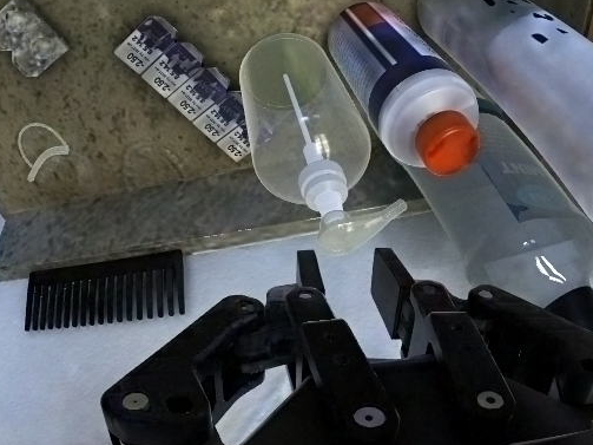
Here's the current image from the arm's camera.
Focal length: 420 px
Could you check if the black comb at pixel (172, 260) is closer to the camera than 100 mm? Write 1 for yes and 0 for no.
0
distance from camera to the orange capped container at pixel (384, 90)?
223 mm
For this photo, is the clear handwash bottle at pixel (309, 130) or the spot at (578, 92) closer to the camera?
the spot at (578, 92)
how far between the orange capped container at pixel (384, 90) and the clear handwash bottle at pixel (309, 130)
50 mm
